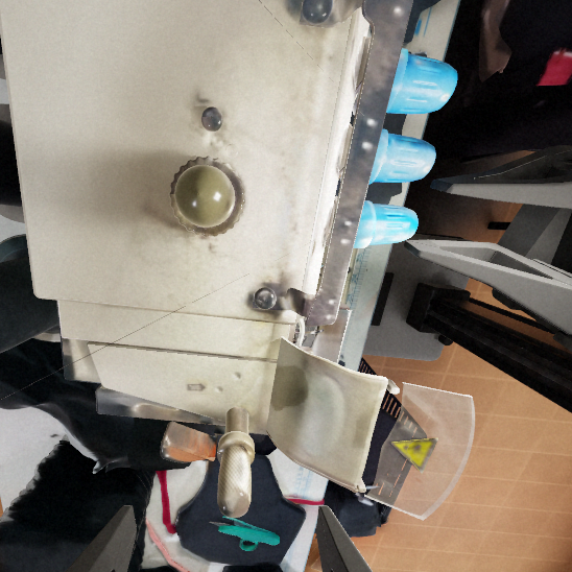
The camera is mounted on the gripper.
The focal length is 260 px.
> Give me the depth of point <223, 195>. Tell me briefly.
Somewhere near 8.1 cm.
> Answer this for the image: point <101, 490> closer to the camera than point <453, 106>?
yes
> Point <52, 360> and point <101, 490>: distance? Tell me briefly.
They're about 17.6 cm apart.
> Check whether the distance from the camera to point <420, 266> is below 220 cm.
yes
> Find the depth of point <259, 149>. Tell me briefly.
Point <259, 149> sits about 10.0 cm away.
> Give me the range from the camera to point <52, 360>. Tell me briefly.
Its depth is about 25.4 cm.
